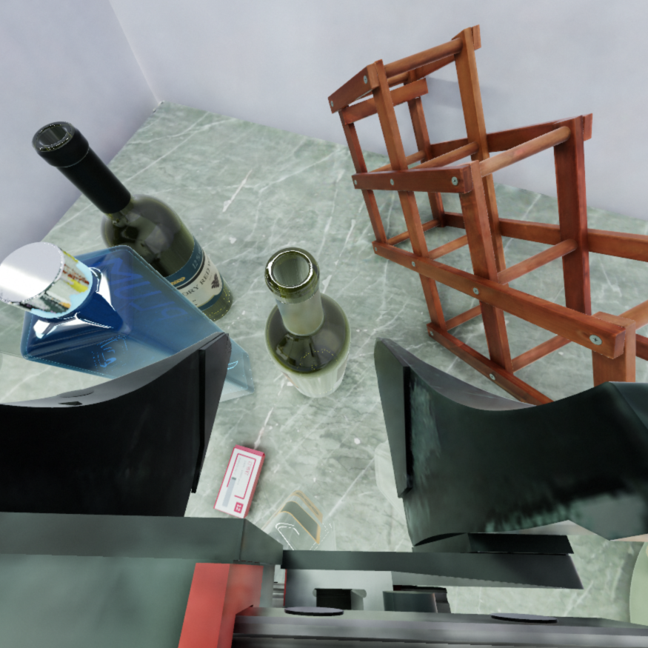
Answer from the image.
* **side shift to align with the brown wooden wine rack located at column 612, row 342:** 190 millimeters to the right
* **TCP to the brown wooden wine rack along tool axis:** 26 millimeters
* **measured depth of the dark green wine bottle located at column 313, row 336:** 222 millimeters
* **the point at column 461, row 35 left/right of gripper:** right
* **forward TCP travel left to the point at column 274, row 303:** 221 millimeters
